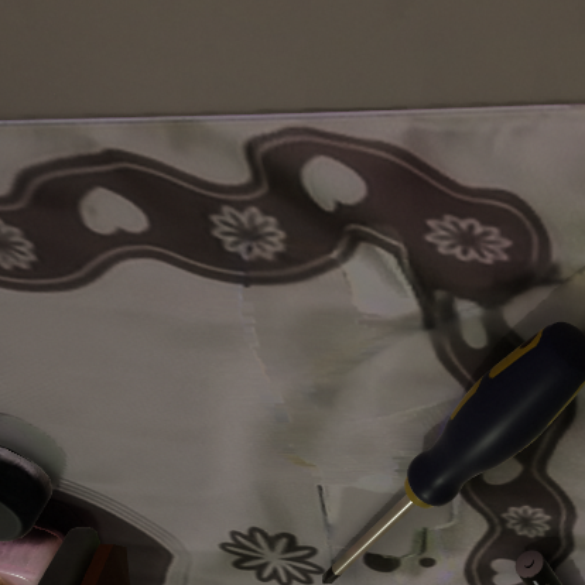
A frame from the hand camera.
Of the aa battery @ (544, 578) and point (376, 45), which one is farther from the camera? -> The aa battery @ (544, 578).
Of point (174, 168) and point (60, 365), which one is farther from the camera? -> Point (60, 365).
Of point (255, 464) and point (228, 270), which one is farther from the camera? -> Point (255, 464).
Of point (262, 149) and point (580, 423), which one is farther from the camera? -> Point (580, 423).
